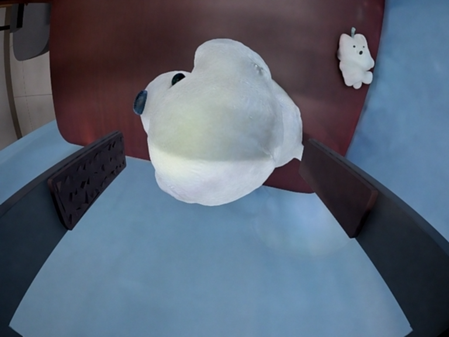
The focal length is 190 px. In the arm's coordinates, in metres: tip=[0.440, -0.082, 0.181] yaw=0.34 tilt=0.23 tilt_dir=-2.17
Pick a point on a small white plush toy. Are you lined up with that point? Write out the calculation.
Small white plush toy: pixel (354, 61)
Spot straight below the gripper: (239, 95)
Offset right in the picture: about 0.144 m
Offset up in the picture: about 0.074 m
Picture right, in the arm's axes = (cos(yaw), sin(yaw)) = (cos(0.34), sin(0.34)) = (0.943, 0.333)
Picture up, in the arm's axes = (-sin(yaw), cos(yaw)) = (-0.333, 0.943)
Move = offset right * picture right + offset up * picture up = 0.144 * (0.943, 0.333) + 0.074 * (-0.333, 0.943) = (0.111, 0.118) m
Target = tip + move = (0.440, -0.082) + (0.111, 0.118) = (0.551, 0.036) m
Distance to move = sqrt(0.111^2 + 0.118^2) = 0.162 m
Lined up (within 0.02 m)? 0.162 >= 0.02, so no
